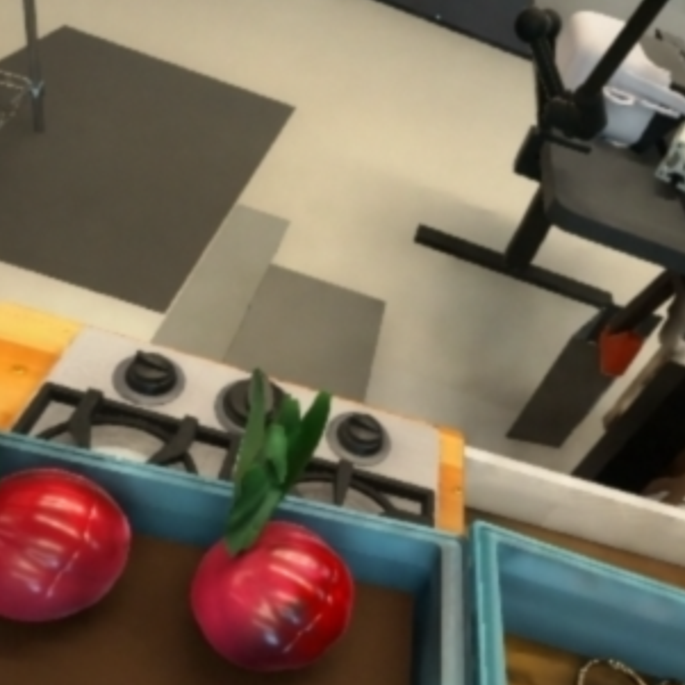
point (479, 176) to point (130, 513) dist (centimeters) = 222.7
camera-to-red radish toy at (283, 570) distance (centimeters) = 20.5
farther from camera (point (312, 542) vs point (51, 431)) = point (51, 431)
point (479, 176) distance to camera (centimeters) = 230.0
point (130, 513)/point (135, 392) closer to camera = point (130, 513)
